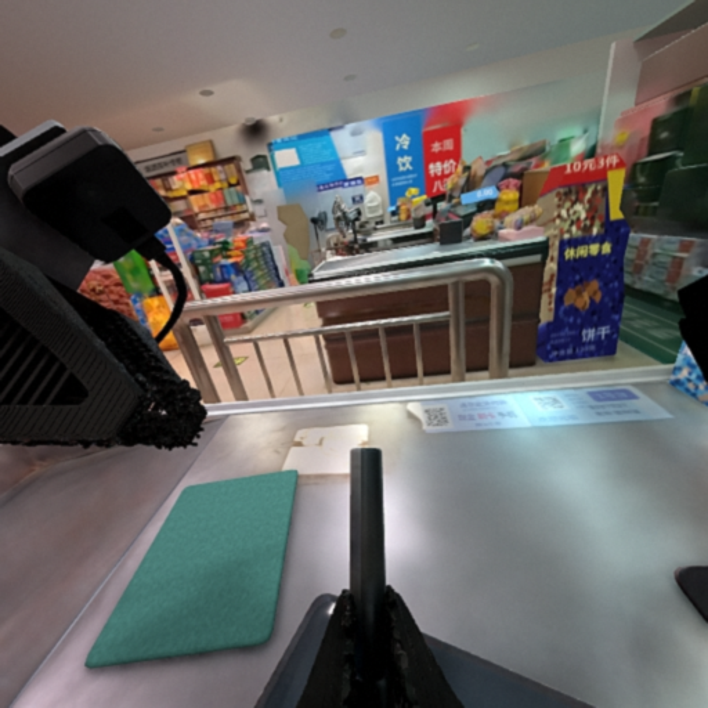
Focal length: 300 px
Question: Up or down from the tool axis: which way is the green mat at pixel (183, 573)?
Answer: Down

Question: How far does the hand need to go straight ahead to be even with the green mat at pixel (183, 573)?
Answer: 18.6 centimetres

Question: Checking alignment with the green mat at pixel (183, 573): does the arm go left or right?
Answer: Left

